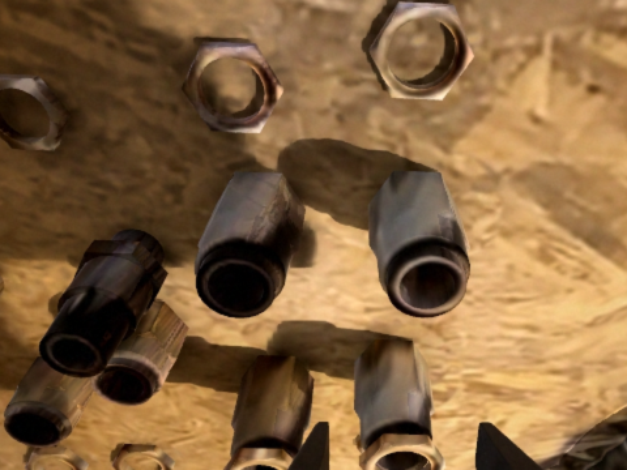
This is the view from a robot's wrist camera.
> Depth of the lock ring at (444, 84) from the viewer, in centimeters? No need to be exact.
Maybe 15 centimeters.
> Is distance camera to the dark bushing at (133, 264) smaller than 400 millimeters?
Yes
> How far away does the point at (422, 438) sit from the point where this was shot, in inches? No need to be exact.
7 inches from the camera.
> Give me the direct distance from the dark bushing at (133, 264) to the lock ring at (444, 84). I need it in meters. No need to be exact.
It's about 0.11 meters.
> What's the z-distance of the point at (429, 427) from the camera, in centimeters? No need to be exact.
18 centimeters, roughly.
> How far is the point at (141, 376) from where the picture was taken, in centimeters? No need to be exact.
18 centimeters or so.
